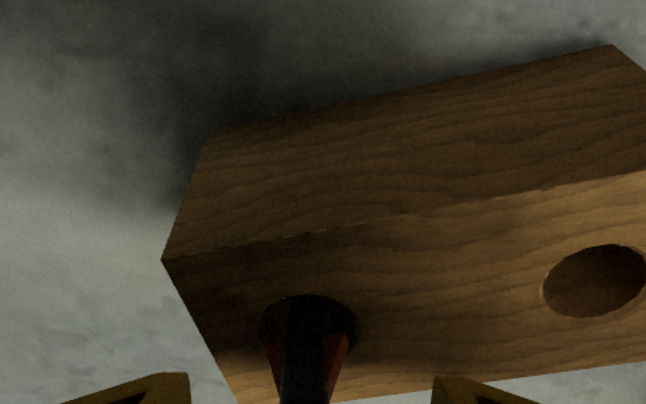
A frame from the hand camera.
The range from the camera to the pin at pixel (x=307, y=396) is 3.7 inches.
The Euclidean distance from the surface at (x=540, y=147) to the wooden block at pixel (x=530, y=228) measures 0.6 inches.
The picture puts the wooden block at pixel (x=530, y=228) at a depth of 3.7 inches.
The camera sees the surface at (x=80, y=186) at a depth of 5.9 inches.
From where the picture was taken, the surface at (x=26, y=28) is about 4.9 inches away.
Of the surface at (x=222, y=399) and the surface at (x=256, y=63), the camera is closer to the surface at (x=256, y=63).
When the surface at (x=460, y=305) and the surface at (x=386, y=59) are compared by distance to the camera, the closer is the surface at (x=460, y=305).
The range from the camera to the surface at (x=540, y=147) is 3.9 inches.
